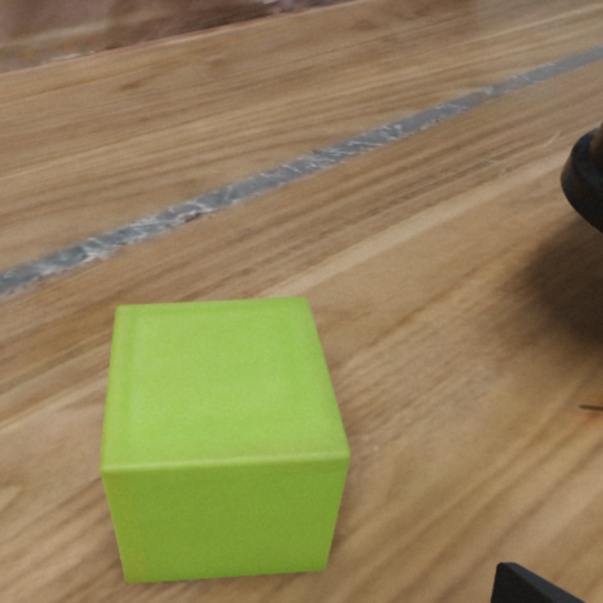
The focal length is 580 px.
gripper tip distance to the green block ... 1.4 inches
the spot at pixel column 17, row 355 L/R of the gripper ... Left
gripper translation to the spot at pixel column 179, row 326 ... Left 0.3 inches, up 1.0 inches, forward 2.6 inches
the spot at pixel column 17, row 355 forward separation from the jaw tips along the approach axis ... 5.0 inches
